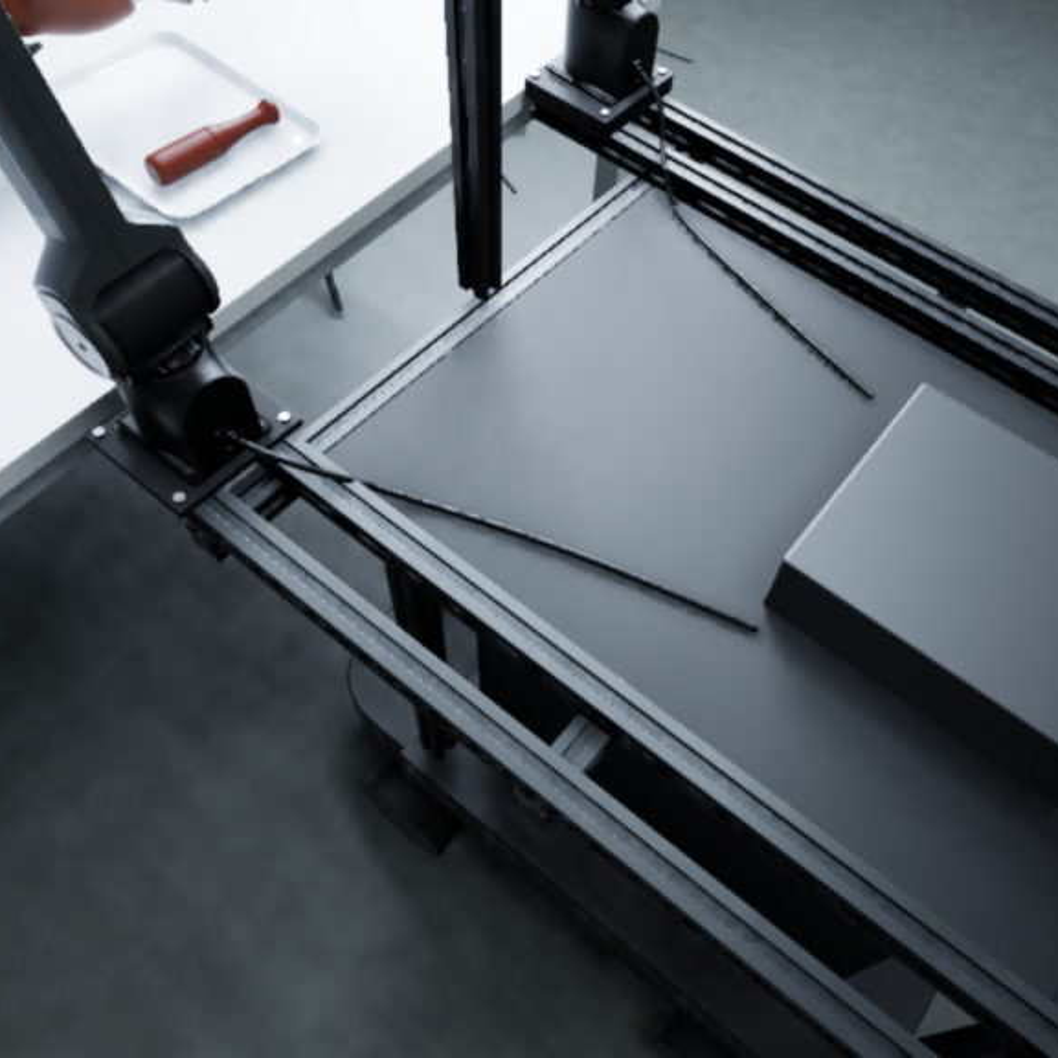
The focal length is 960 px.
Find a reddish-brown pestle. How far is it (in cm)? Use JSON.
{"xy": [166, 173], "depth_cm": 89.1}
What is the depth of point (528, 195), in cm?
208.9
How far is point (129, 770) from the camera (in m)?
1.36
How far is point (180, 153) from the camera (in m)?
0.90
